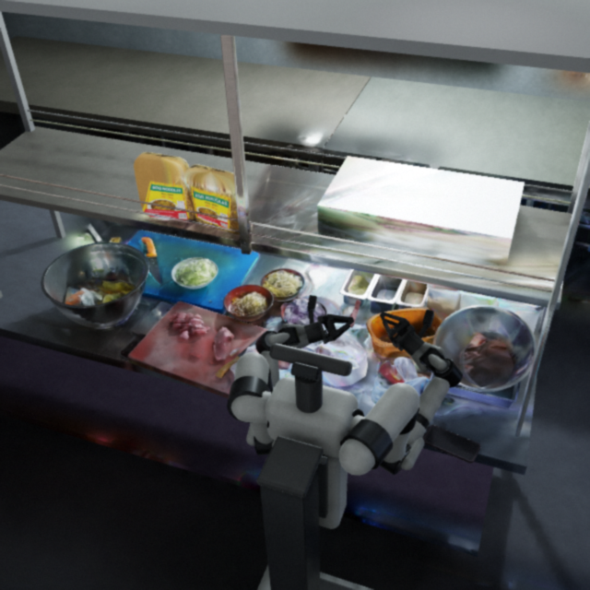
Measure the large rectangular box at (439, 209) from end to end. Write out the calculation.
Actual span ~ 54.2 cm
Edges: (326, 190), (516, 223)
Apparent span = sqrt((516 - 326)**2 + (223 - 190)**2) = 193 px
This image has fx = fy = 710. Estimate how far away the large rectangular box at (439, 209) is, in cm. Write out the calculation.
Distance from the camera = focal length * actual span / apparent span = 710 * 54.2 / 193 = 199.4 cm
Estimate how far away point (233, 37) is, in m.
1.682
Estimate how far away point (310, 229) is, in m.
2.102
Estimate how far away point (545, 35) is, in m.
1.526
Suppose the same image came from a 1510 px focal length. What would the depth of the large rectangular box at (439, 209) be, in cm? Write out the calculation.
Distance from the camera = focal length * actual span / apparent span = 1510 * 54.2 / 193 = 424.1 cm
